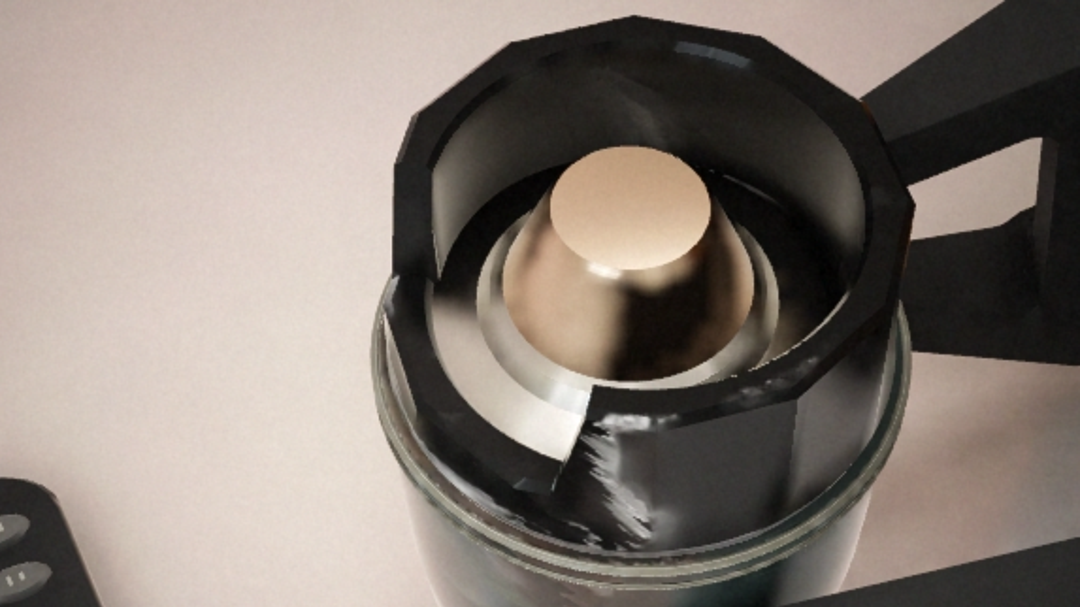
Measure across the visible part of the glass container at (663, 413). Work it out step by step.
True span ≈ 6.0 cm
Edges: (371, 374), (893, 445)
Span in pixels = √((893 − 371)² + (445 − 374)²) = 527 px
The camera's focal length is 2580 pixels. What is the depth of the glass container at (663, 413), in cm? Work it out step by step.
Depth = focal length × true span / span in pixels = 2580 × 6.0 / 527 = 29.4 cm
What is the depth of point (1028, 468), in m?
0.38
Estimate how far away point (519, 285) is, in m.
0.28
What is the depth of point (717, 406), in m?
0.26
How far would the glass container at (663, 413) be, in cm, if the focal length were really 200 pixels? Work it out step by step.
Depth = focal length × true span / span in pixels = 200 × 6.0 / 527 = 2.3 cm
